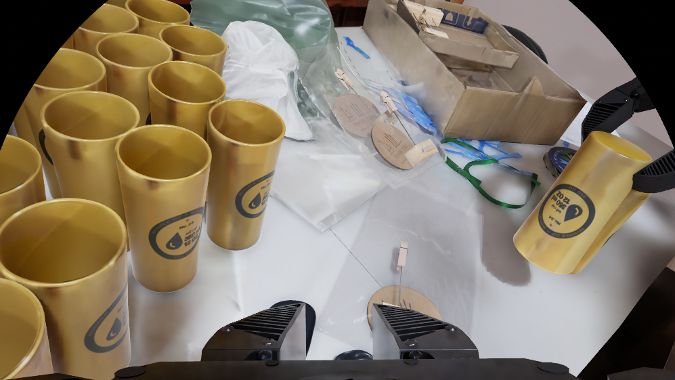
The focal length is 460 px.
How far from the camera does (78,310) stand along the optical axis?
0.257 m

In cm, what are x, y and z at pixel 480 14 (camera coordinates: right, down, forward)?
(32.0, -39.3, 103.3)

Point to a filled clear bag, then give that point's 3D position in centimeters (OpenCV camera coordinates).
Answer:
[385, 118], at (6.8, -10.0, 65.1)

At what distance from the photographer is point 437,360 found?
82mm

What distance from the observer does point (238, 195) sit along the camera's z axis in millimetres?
404

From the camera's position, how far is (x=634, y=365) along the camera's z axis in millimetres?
855

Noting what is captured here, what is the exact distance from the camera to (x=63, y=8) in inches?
0.59

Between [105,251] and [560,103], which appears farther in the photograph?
[560,103]

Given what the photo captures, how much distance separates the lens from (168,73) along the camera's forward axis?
424 millimetres

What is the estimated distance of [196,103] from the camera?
1.275ft

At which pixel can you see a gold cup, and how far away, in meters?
(242, 164), 0.379 meters

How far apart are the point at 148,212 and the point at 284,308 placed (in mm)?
193

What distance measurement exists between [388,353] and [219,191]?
11.26 inches

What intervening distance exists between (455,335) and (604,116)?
386mm

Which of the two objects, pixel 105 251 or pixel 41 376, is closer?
pixel 41 376

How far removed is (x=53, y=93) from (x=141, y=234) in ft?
0.423

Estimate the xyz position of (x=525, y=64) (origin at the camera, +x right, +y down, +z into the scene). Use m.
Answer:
(0.371, -0.249, 0.913)

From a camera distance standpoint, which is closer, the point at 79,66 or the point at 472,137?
the point at 79,66

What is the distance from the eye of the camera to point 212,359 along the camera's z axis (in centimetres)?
12.2
